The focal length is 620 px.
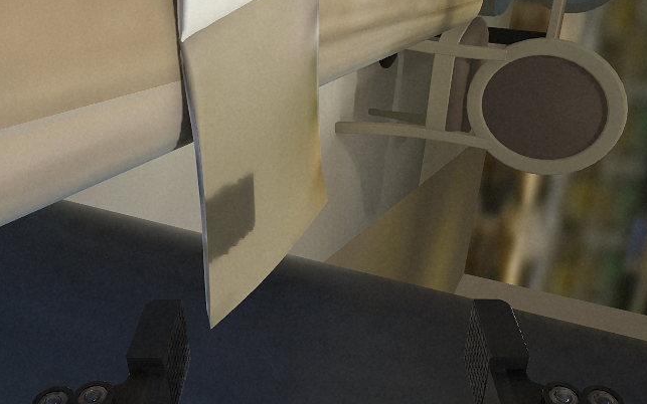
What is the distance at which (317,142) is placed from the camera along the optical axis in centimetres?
21.2

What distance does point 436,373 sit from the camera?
22.4 centimetres

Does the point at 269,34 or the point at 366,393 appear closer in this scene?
the point at 269,34

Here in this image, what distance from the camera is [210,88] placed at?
0.476 feet

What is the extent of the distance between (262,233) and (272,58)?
0.176 feet

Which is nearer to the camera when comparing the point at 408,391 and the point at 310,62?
the point at 310,62

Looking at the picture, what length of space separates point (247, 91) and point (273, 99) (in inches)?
0.61

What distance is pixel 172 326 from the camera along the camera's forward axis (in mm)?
128

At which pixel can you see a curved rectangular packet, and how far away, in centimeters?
[252,14], 15.4 centimeters

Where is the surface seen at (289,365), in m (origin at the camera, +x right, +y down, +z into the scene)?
(-0.013, 0.062, 0.232)

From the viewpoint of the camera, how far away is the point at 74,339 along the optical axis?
0.254m

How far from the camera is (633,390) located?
0.707 feet

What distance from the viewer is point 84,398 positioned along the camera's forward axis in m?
0.112

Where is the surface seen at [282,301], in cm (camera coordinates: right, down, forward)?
(-1.7, 4.1, 25.6)

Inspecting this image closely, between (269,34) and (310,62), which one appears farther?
(310,62)

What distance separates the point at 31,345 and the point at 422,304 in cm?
16.4

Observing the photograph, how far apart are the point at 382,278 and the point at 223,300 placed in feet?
0.404

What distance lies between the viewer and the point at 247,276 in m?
0.188
